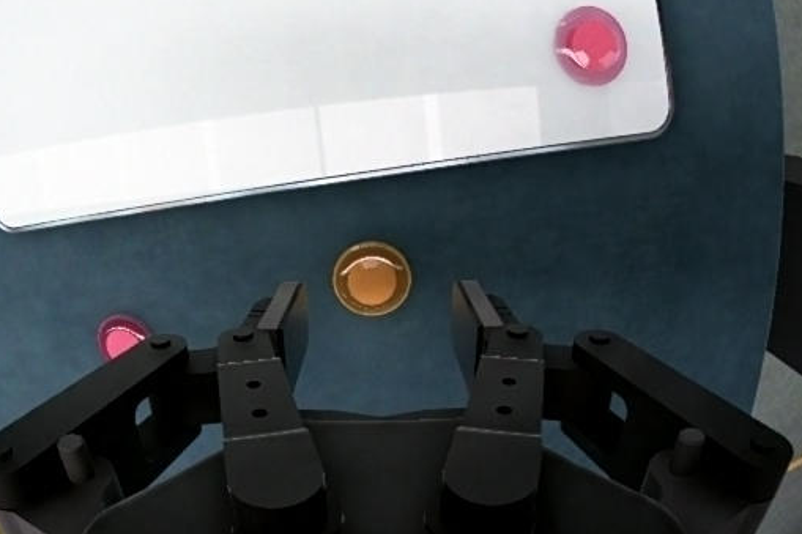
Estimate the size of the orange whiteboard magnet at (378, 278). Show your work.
Real span ~ 3.0 cm
Edges: (332, 278), (411, 278)
Span in the image = 411 - 332 = 79 px
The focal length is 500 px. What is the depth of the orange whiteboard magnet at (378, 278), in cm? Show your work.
Distance from the camera = focal length * real span / span in the image = 500 * 3.0 / 79 = 19.0 cm
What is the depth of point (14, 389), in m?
0.211
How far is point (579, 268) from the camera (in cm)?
19.7
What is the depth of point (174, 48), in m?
0.173
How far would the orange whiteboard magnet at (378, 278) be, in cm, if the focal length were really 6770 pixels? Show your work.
Distance from the camera = focal length * real span / span in the image = 6770 * 3.0 / 79 = 257.1 cm
